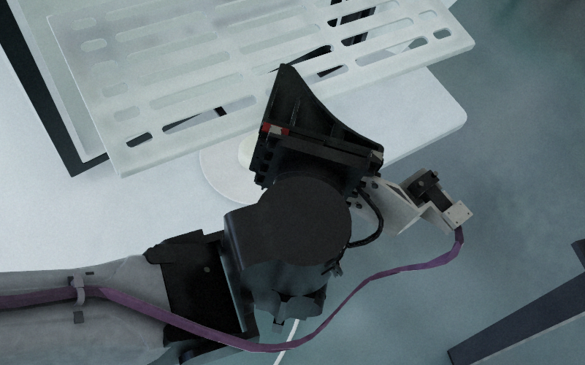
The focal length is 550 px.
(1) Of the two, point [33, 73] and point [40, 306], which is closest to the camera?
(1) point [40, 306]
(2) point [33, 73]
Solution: 1
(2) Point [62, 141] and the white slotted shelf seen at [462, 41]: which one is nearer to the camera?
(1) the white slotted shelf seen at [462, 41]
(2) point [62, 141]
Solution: 1
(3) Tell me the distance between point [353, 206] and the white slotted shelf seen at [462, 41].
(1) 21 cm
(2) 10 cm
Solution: 1
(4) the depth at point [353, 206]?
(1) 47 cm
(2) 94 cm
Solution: 1
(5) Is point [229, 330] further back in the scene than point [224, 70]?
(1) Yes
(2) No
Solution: 2
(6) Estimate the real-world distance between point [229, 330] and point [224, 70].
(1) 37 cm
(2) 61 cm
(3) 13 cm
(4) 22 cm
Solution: 4
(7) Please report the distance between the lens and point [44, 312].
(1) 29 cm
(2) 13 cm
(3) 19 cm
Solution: 1
